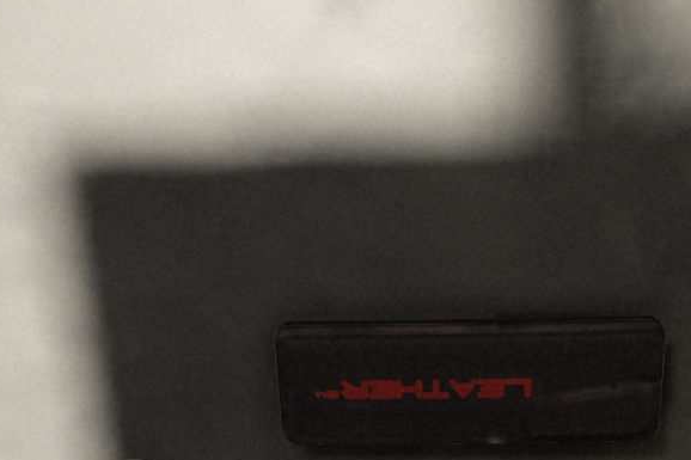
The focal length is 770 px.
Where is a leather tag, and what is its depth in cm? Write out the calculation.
Location: (422, 372)
Opposite edges: (277, 384), (662, 377)
Span in pixels = sqrt((662 - 277)^2 + (384 - 377)^2) = 385 px
True span ≈ 6.6 cm
Distance from the camera = focal length * true span / span in pixels = 770 * 6.6 / 385 = 13.2 cm
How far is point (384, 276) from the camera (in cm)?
12.9
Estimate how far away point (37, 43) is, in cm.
11.8
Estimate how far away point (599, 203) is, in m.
0.126
